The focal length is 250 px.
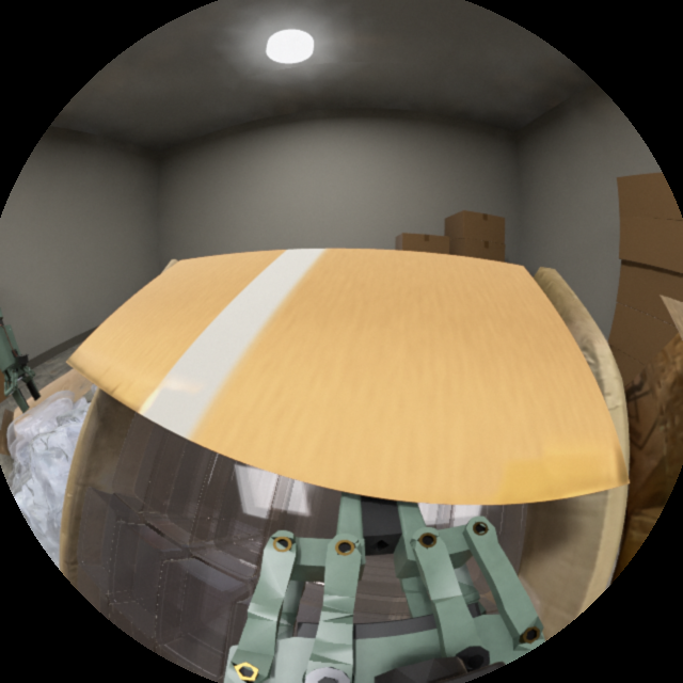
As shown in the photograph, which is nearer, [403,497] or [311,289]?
[403,497]

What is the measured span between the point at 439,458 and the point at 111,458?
363 millimetres

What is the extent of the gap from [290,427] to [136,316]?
221 mm

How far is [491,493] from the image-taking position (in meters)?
0.071

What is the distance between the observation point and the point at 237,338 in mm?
153

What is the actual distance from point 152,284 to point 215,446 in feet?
0.913

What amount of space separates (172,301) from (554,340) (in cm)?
32.8

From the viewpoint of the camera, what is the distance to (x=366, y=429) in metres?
0.101

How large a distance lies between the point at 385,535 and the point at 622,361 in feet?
6.209

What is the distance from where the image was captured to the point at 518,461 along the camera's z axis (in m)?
0.078

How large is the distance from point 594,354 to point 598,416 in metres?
0.085

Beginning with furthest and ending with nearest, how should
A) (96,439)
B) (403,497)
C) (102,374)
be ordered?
(96,439)
(102,374)
(403,497)

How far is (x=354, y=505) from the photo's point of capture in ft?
0.260

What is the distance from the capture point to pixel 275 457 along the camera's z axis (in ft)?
0.304

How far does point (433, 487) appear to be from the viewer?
0.078m

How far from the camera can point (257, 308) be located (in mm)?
179

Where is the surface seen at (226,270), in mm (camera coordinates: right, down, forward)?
(-126, -78, 247)

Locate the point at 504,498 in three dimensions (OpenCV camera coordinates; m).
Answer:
(0.062, 0.060, 0.068)

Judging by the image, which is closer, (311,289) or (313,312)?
(313,312)

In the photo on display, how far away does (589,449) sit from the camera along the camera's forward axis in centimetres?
7.0

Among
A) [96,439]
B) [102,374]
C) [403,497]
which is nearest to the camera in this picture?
[403,497]

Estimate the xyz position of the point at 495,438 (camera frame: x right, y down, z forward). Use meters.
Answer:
(0.067, 0.042, 0.089)

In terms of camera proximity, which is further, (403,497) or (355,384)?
(355,384)
